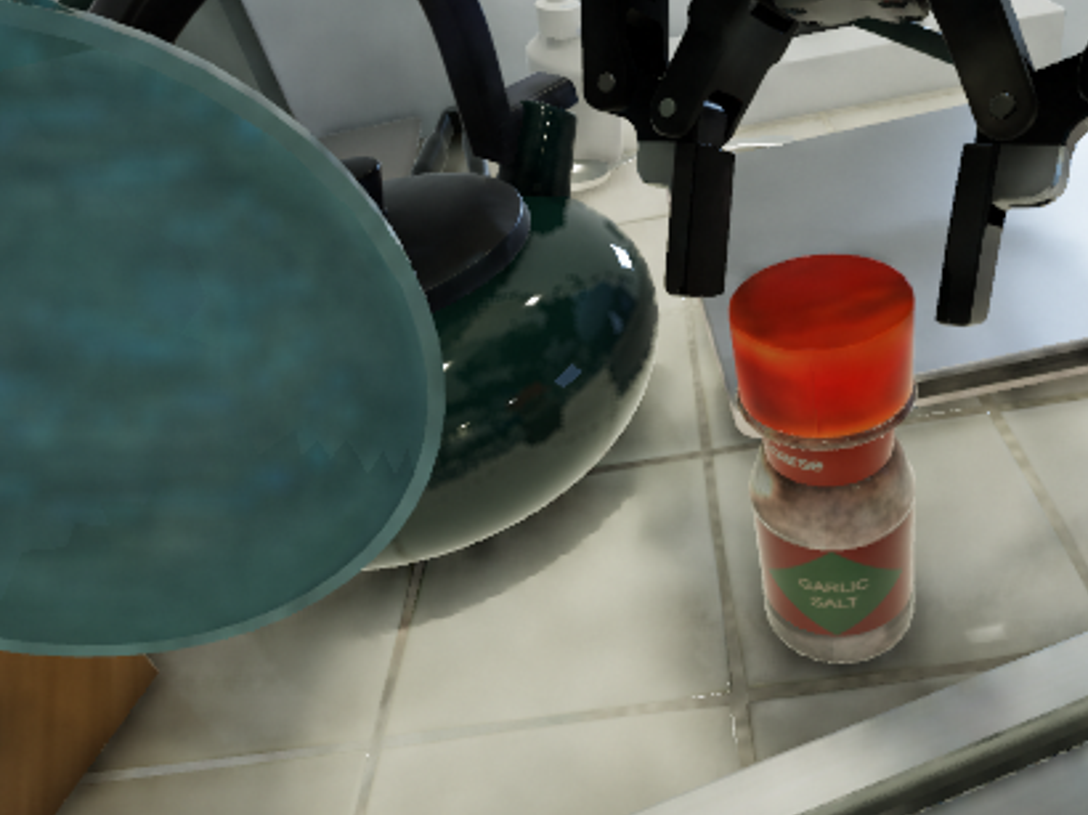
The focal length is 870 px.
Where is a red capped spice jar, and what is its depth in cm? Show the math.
Pixel: (831, 521)
Edges: (756, 532), (915, 515)
Size in the image = √((915 - 756)² + (532 - 515)²) = 160 px
Physical size ≈ 4.2 cm
Distance = focal length · physical size / size in the image = 870 · 4.2 / 160 = 22.8 cm
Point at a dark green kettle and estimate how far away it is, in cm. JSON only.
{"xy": [585, 367], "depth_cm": 29.3}
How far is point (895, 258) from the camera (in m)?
0.403
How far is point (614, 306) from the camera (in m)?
0.310
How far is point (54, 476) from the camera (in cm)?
10.6
